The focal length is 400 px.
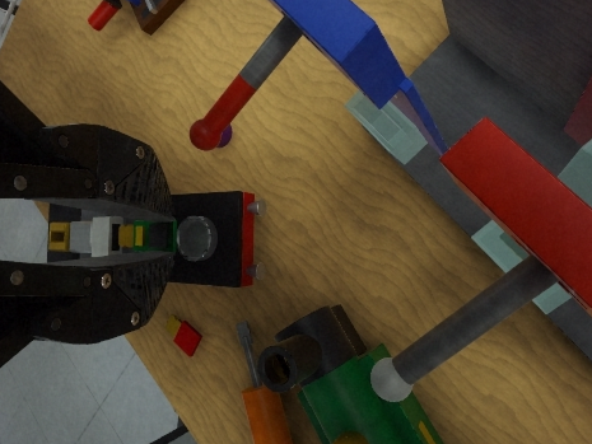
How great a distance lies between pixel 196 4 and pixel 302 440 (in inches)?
10.96

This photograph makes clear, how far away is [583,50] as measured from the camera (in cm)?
10.6

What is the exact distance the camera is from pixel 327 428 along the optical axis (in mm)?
169

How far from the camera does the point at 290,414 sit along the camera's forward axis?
21.7 centimetres

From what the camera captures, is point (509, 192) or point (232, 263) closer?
point (509, 192)

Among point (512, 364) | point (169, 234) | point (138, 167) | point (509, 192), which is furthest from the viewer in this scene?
point (169, 234)

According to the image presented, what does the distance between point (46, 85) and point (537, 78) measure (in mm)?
366

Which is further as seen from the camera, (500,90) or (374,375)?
(500,90)

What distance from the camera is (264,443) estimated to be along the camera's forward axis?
7.97 inches

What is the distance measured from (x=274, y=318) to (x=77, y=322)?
0.124 m

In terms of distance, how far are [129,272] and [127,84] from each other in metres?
0.199

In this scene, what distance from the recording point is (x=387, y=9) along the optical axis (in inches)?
8.07

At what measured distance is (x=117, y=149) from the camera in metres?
0.136

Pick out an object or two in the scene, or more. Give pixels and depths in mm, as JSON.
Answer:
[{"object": "screwdriver", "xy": [274, 443], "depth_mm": 202}, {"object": "red plug", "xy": [185, 339], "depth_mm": 251}, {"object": "red panel", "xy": [521, 213], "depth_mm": 50}, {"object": "blue slab", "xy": [386, 108], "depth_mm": 131}]

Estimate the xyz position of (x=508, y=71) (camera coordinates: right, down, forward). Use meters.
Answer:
(0.086, -0.061, 0.162)

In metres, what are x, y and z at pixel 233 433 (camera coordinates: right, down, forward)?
(-0.037, 0.126, 0.234)

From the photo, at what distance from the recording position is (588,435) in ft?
0.515

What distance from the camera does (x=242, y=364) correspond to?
23.4cm
